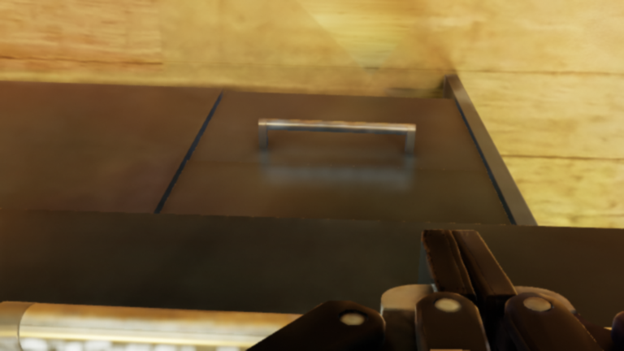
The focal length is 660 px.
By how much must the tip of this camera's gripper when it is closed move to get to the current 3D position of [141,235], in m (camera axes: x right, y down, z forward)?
(-0.103, 0.002, 0.097)

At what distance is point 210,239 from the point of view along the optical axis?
26.3 cm

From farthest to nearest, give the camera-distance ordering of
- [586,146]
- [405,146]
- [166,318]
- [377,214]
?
[586,146]
[405,146]
[377,214]
[166,318]

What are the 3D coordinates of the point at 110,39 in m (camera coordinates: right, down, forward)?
(-0.302, -0.205, 0.989)

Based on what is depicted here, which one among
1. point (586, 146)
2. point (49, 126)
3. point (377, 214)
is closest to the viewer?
point (377, 214)

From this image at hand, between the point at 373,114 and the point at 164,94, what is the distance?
0.280 metres

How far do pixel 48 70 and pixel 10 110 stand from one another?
22.4cm

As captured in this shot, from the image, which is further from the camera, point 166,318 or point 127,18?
point 127,18

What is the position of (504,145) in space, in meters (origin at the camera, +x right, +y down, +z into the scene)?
(0.302, -0.047, 1.035)

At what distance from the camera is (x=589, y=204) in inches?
42.20

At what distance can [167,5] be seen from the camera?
0.964 metres

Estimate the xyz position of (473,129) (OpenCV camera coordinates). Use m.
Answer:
(0.192, -0.055, 0.784)

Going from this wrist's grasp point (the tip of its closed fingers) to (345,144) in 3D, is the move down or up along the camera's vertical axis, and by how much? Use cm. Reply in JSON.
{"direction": "up", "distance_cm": 5.8}

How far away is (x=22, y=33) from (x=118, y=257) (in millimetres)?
861

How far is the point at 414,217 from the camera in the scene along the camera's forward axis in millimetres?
591

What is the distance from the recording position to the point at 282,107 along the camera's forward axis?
85.2 cm

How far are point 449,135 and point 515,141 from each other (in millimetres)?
298

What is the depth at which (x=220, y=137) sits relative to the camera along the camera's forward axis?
754mm

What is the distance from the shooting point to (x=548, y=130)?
3.348 feet

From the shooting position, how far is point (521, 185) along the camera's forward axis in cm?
106.3

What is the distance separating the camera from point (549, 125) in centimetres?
101.7

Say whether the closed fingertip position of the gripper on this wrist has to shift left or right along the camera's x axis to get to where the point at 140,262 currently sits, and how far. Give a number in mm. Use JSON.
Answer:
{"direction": "left", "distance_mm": 99}

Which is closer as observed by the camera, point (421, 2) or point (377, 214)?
point (377, 214)

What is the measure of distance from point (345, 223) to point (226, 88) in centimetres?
76.8

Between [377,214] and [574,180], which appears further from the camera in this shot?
[574,180]

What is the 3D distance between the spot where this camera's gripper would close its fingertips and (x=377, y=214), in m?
0.426

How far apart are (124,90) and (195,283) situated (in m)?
0.706
